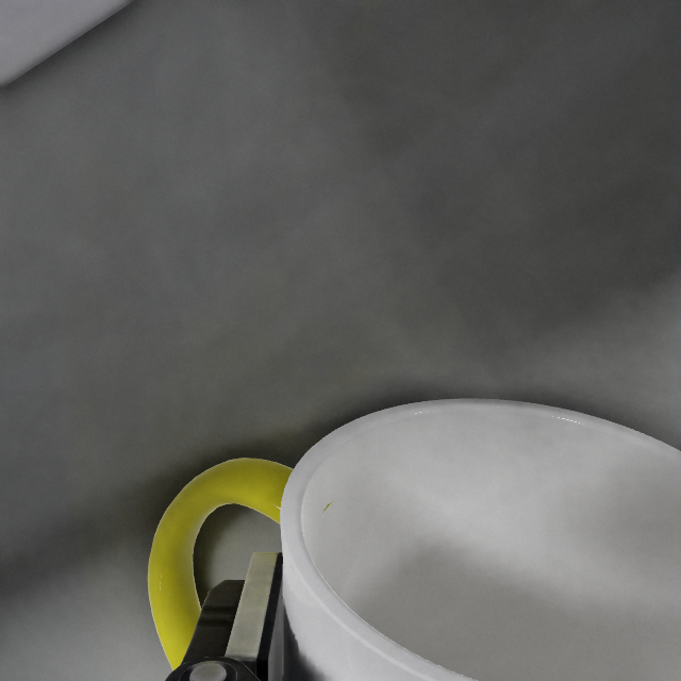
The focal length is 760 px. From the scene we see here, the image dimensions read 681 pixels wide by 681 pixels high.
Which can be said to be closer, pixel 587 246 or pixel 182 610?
pixel 587 246

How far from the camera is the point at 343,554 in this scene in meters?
0.158

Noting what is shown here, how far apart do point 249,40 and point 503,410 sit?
89mm

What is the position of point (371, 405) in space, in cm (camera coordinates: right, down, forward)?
(0.7, 1.4, 16.7)

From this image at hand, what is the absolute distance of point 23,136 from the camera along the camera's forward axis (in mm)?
146

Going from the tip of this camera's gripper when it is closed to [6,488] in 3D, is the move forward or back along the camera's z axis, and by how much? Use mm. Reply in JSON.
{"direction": "forward", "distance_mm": 19}

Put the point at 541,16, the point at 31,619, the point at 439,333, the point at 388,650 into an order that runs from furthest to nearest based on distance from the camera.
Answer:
1. the point at 31,619
2. the point at 439,333
3. the point at 541,16
4. the point at 388,650

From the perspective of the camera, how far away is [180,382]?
0.542 feet

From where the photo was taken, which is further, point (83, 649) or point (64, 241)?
point (83, 649)

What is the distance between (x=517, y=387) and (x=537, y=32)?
0.233 ft

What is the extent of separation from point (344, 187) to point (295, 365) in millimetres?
39

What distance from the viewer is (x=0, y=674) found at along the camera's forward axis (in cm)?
19.9

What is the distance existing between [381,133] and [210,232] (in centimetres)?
3.9

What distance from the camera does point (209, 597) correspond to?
0.436 feet

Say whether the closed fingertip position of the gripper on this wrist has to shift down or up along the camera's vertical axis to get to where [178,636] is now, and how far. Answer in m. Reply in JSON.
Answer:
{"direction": "down", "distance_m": 0.020}

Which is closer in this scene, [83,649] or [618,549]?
[618,549]

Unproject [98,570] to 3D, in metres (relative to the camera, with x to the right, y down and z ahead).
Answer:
(-0.059, 0.056, 0.185)

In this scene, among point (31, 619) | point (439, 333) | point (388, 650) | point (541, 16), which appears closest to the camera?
point (388, 650)

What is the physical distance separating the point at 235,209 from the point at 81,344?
45 mm

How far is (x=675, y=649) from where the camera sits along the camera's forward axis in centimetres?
15.0

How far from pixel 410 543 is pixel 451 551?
0.011 metres

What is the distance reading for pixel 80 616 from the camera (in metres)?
0.191

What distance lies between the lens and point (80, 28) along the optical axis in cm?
13.3

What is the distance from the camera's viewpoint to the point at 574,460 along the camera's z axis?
16.1 centimetres

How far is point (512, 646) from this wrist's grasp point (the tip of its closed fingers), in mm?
38

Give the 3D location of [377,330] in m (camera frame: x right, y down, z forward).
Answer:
(0.008, -0.002, 0.160)

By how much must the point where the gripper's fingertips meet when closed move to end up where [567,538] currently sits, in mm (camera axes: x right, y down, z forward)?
(19, -5, 10)
